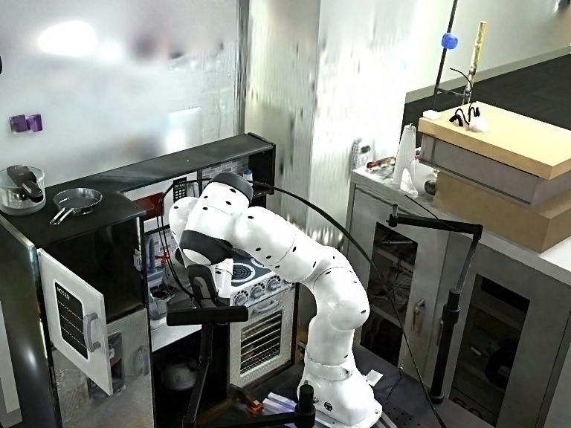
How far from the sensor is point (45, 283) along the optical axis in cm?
160.5

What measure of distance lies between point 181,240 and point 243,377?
1034 millimetres

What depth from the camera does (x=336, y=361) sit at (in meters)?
1.616

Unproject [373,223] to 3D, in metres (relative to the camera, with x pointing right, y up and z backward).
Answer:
(0.321, -0.034, -2.448)

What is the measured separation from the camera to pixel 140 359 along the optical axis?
6.340 ft

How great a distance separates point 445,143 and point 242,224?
97.0cm

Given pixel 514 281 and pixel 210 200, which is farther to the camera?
pixel 514 281

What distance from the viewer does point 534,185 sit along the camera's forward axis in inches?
76.59

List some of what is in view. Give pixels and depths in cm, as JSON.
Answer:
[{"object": "white door", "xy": [82, 319], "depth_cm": 151.8}, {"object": "oven door", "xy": [266, 342], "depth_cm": 235.8}, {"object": "silver pot", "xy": [10, 202], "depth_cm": 167.4}]

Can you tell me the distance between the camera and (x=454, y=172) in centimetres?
213.8

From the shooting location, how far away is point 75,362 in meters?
1.630

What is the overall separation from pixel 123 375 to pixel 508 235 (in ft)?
3.989

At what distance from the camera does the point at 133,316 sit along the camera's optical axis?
1.854 m

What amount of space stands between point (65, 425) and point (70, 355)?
32.3cm

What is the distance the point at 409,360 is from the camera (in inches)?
98.62

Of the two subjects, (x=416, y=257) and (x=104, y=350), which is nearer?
(x=104, y=350)

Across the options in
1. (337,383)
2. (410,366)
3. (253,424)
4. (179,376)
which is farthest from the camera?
(410,366)

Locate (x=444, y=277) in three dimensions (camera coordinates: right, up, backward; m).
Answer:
(0.538, -0.214, -2.264)
